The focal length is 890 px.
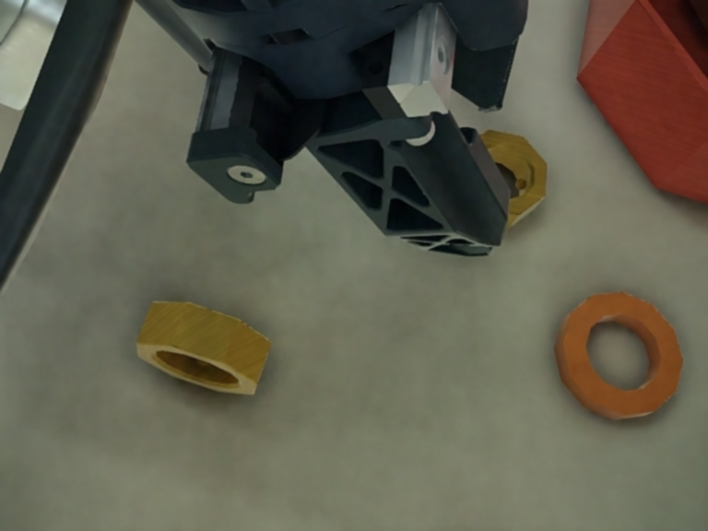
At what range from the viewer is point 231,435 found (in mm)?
204

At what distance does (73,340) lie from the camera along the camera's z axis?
20.6cm

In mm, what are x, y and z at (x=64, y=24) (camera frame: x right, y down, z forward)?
(-22, -18, 68)

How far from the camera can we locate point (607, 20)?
24.0 cm

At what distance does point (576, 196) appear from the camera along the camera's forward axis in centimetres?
24.3

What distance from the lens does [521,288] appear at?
0.230m

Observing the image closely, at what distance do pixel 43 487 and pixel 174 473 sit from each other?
2.8cm

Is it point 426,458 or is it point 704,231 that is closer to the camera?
point 426,458

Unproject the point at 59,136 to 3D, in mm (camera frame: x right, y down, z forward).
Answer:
(-23, -10, 69)

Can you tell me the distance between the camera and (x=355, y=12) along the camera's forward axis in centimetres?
12.7

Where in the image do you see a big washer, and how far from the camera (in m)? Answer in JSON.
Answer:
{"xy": [600, 395], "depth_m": 0.216}

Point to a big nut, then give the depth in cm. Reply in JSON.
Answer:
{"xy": [179, 340], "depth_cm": 18.2}

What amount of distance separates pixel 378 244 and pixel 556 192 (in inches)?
2.08

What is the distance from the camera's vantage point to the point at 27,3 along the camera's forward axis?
146 millimetres

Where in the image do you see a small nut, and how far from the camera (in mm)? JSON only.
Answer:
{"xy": [516, 161], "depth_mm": 236}

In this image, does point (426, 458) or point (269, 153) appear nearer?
point (269, 153)

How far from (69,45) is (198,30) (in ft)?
0.252

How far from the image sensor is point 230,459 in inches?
7.97

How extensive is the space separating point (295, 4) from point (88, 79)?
0.062 m

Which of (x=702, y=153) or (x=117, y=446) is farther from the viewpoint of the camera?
(x=702, y=153)
